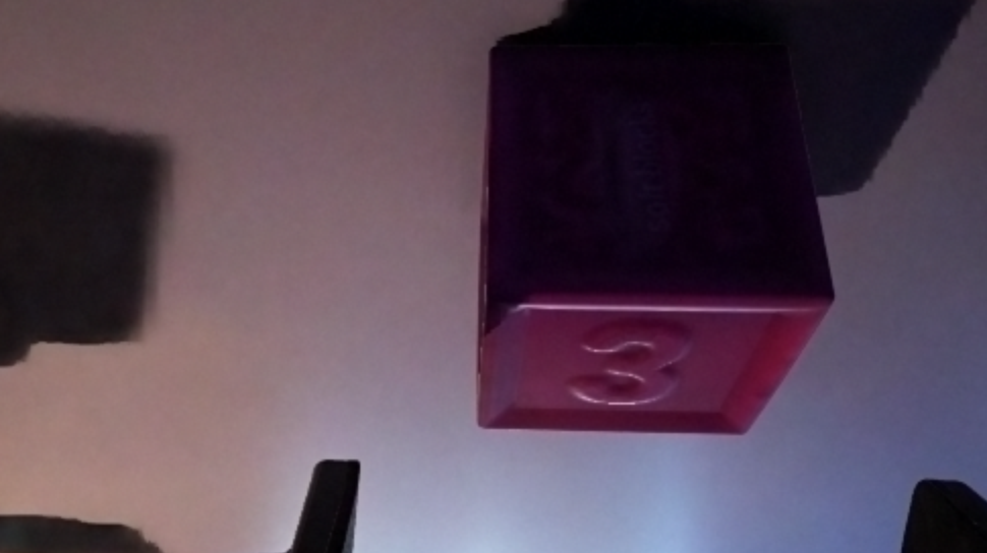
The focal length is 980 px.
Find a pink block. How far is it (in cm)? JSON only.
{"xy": [601, 153], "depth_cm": 16.8}
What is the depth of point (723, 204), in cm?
16.2
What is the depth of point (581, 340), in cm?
16.9
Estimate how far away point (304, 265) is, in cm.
25.1
